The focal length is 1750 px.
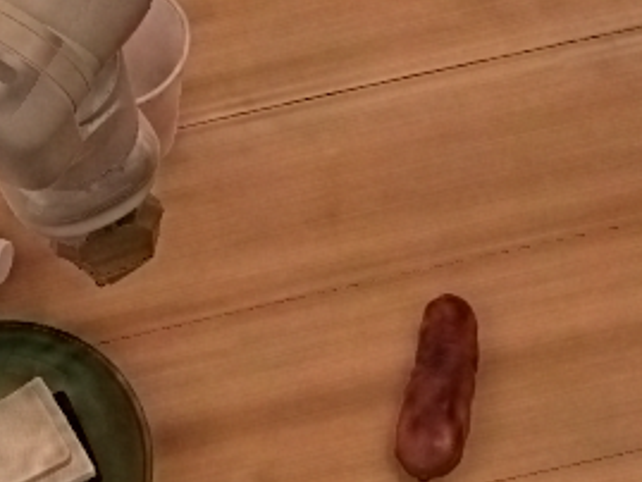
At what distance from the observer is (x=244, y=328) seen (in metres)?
1.177

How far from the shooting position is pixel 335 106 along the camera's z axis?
125.6 centimetres

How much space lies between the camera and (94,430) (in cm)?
112.3

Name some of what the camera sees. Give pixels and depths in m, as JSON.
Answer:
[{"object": "off-white stepped block", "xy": [27, 452], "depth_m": 1.067}]

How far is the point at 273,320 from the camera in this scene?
117.8 centimetres

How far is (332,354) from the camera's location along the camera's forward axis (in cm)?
116.5

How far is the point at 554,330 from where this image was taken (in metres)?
1.165

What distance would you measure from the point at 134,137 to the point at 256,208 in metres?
0.328

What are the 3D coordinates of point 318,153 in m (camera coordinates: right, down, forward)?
(-0.002, -0.061, 1.238)

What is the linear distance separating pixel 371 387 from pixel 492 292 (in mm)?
107

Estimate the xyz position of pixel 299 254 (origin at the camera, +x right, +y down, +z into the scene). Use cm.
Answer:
(-1.5, 0.9, 120.1)

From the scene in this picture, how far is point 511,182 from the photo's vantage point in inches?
48.01

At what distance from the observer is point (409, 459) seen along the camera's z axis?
3.605 feet
